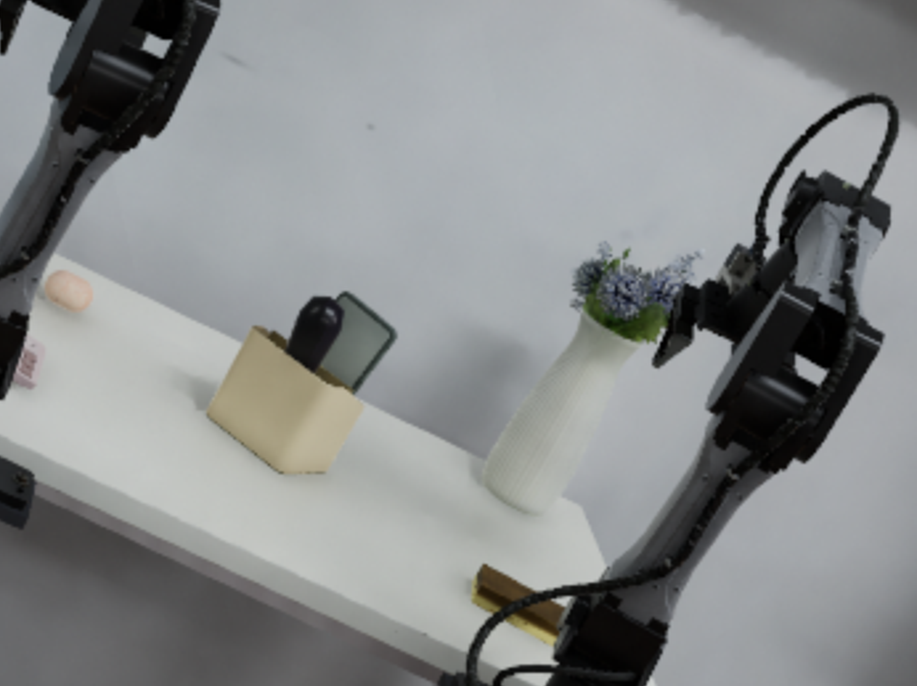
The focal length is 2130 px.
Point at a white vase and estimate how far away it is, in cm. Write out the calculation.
Location: (560, 435)
Endpoints: (509, 505), (604, 327)
Size in the image = sqrt((604 - 509)**2 + (505 - 327)**2) = 202 px
Actual size ~ 23.6 cm
Depth = focal length * actual size / size in the image = 2130 * 23.6 / 202 = 248.9 cm
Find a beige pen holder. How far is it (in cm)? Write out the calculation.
Location: (284, 414)
Endpoints: (231, 367), (339, 449)
Size in the image = sqrt((339 - 231)**2 + (449 - 367)**2) = 136 px
Actual size ~ 14.5 cm
Depth = focal length * actual size / size in the image = 2130 * 14.5 / 136 = 227.1 cm
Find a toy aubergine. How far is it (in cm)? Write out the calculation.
Location: (316, 337)
Endpoints: (299, 362), (331, 299)
Size in the image = sqrt((331 - 299)**2 + (362 - 299)**2) = 71 px
Actual size ~ 7.3 cm
Depth = focal length * actual size / size in the image = 2130 * 7.3 / 71 = 219.0 cm
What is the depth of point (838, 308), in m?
1.737
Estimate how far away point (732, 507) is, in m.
1.781
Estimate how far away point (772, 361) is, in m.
1.726
